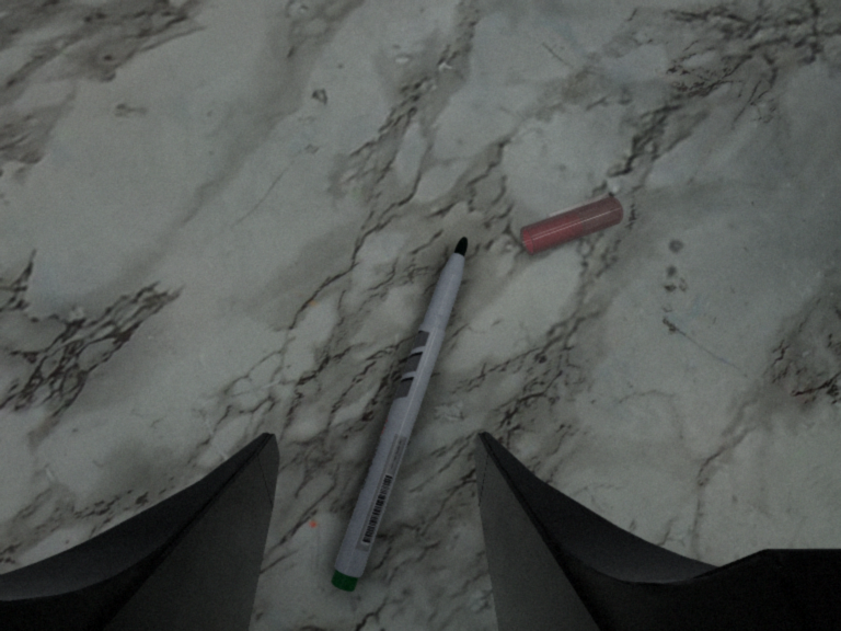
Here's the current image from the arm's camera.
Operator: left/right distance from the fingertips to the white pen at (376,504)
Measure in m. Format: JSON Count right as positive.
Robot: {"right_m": -0.004}
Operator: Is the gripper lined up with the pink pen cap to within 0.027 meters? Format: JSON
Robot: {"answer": false}
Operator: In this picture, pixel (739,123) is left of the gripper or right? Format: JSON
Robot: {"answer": "right"}
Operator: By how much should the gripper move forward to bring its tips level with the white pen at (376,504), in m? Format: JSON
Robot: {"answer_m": 0.010}
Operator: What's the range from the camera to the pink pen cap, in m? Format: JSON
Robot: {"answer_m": 0.217}
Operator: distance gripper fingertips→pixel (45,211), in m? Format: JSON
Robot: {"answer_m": 0.172}
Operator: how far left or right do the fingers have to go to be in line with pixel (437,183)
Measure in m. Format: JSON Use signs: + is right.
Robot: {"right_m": 0.022}
